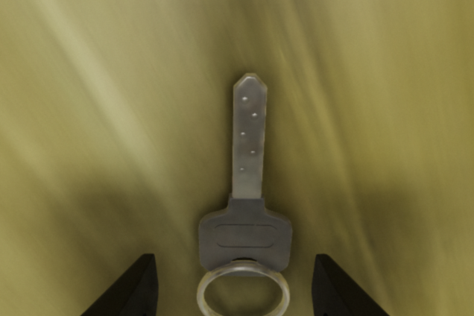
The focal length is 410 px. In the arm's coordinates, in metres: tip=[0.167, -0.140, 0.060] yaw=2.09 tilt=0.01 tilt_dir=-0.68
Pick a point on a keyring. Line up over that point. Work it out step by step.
Keyring: pixel (247, 207)
Going straight down, the gripper lands at: (235, 254)
Gap right in the picture: about 0.003 m
Gap up in the picture: about 0.017 m
Picture right, in the arm's axes = (cos(yaw), sin(yaw)) = (cos(2.09), sin(2.09)) = (-0.496, 0.868)
Picture up, in the arm's axes = (-sin(yaw), cos(yaw)) = (-0.868, -0.496)
Move = gap right * picture right + gap up * picture up = 0.003 * (-0.496, 0.868) + 0.017 * (-0.868, -0.496) = (-0.016, -0.006) m
New position = tip + move = (0.167, -0.140) + (-0.016, -0.006) = (0.151, -0.146) m
Distance to move = sqrt((-0.016)^2 + (-0.006)^2) = 0.017 m
Lined up before moving (within 0.02 m)? 0.017 < 0.02, so yes
